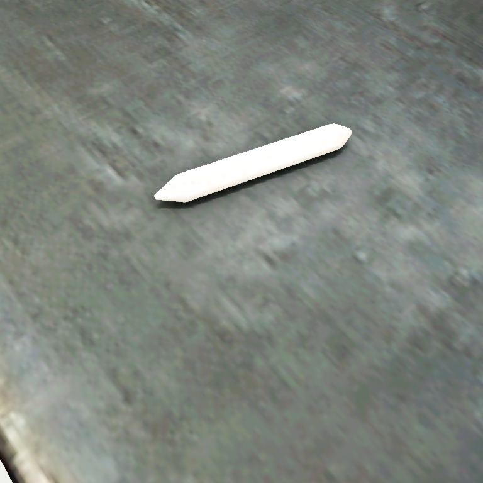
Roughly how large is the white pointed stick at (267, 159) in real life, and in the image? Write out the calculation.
True span ≈ 9.5 cm
Edge pixels: (154, 197), (351, 131)
Apparent span = sqrt((351 - 154)^2 + (197 - 131)^2) = 208 px
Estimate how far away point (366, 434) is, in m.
0.178
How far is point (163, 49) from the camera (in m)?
0.291
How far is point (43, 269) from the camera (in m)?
0.206
